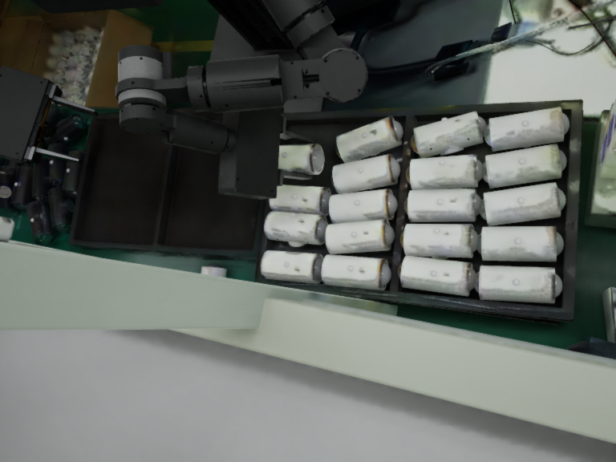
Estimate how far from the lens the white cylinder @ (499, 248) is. 770mm
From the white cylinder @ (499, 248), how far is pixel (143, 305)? 589mm
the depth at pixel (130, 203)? 1232mm
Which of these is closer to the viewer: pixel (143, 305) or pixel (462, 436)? pixel (143, 305)
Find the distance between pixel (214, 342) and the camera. 580mm
